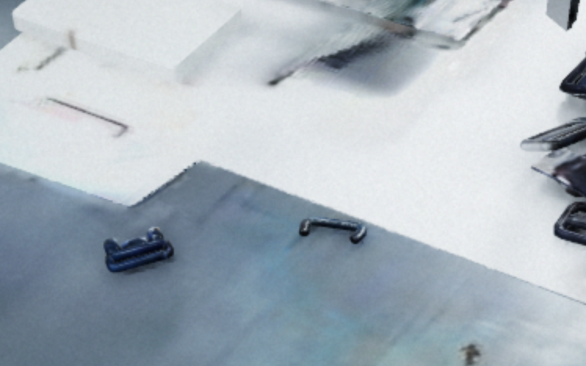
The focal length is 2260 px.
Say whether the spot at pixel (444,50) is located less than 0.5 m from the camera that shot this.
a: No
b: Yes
a
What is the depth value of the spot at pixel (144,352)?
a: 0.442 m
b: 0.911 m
b
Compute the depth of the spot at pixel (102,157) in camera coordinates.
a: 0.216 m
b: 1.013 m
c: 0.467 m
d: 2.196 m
b
